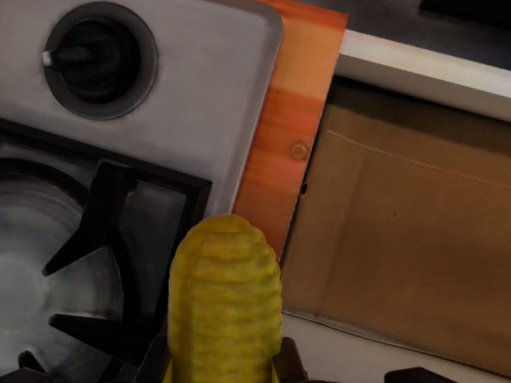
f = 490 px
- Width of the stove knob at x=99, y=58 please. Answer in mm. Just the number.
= 35
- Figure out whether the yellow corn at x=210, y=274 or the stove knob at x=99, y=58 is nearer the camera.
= yellow corn
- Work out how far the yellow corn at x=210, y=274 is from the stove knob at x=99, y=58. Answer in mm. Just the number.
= 110
